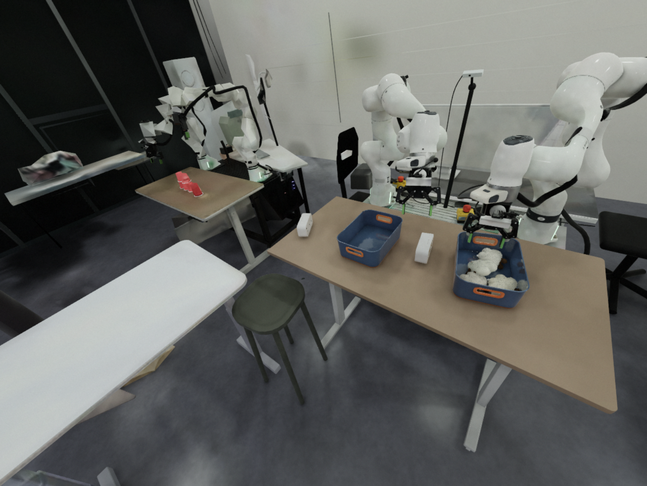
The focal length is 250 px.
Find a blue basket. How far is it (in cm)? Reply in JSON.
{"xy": [378, 241], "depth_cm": 113.5}
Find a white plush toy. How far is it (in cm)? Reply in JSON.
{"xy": [492, 256], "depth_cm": 91.8}
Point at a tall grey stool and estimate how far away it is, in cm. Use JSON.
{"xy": [282, 294], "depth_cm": 121.0}
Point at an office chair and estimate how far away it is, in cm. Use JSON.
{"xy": [620, 241], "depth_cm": 152.6}
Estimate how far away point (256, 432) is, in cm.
138.0
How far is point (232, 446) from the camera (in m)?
1.341
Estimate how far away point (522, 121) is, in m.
1.345
